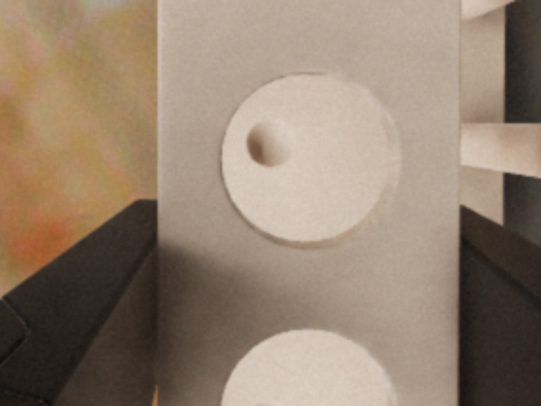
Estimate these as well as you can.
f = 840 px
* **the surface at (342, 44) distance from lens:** 93 mm
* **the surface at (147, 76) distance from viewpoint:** 185 mm
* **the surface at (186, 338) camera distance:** 95 mm
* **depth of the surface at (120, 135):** 186 mm
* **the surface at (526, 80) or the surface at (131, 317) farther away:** The surface at (526, 80)
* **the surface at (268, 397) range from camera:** 175 mm
